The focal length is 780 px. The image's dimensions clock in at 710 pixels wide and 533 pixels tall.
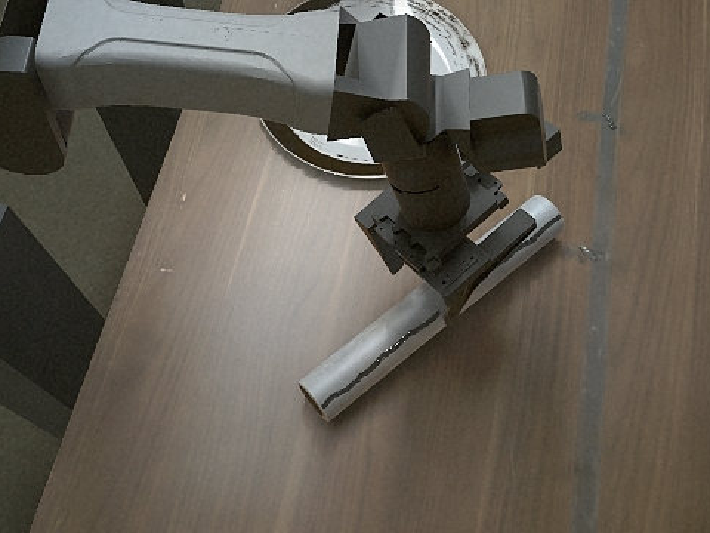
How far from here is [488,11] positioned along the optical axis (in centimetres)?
93.6

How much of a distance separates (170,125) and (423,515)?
0.854 m

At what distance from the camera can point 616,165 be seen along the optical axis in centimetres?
84.9

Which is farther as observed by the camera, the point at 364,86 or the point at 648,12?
the point at 648,12

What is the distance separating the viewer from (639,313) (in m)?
0.780

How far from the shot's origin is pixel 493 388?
749 mm

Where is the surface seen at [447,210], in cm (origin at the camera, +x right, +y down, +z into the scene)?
(7.2, -4.3, 60.9)

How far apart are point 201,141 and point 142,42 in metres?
0.391

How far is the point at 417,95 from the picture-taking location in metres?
0.484

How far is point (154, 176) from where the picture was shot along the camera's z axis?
1502 mm

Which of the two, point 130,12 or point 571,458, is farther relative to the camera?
point 571,458

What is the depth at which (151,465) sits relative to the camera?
719 mm

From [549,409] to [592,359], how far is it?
0.067 metres

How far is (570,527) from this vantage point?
698 mm

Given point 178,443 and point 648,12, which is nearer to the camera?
point 178,443

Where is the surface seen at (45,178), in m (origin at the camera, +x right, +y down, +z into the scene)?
(-0.734, -0.209, 1.845)

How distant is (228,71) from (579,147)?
1.636ft
